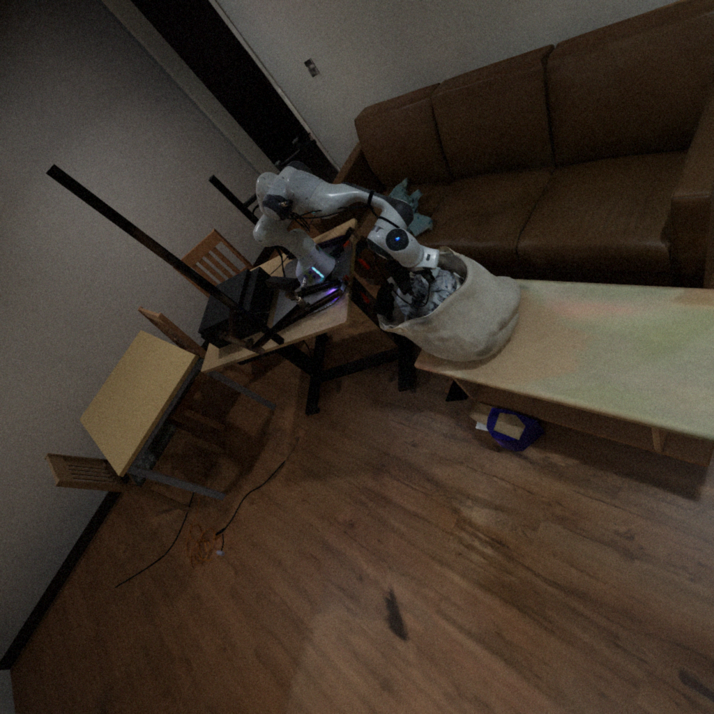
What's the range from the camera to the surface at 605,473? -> Around 1.59 m
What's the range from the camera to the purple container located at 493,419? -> Around 1.80 m
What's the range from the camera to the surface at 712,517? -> Around 1.36 m
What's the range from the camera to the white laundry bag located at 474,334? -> Around 1.46 m
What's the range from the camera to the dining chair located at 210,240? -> Around 2.91 m
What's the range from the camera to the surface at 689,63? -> Around 1.42 m
